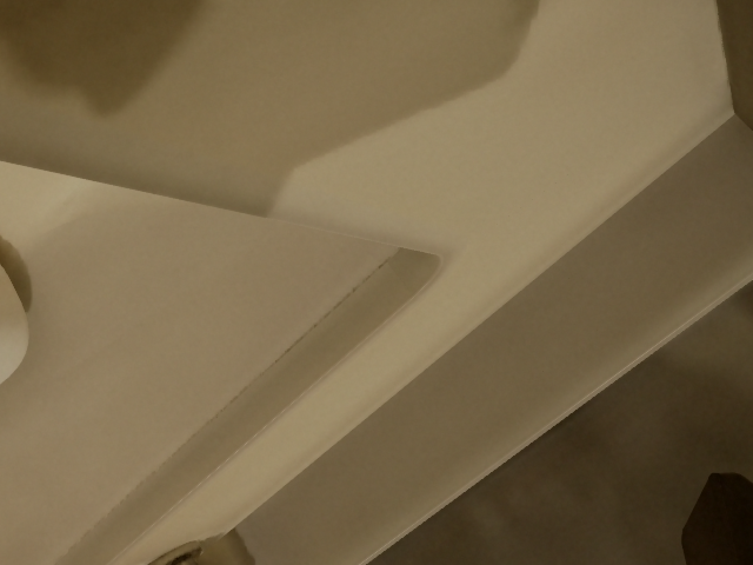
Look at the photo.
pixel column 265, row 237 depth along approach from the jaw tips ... 22 centimeters
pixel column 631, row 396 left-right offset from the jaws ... Right: 16 centimeters
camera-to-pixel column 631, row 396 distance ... 40 centimeters
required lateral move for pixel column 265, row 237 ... Left
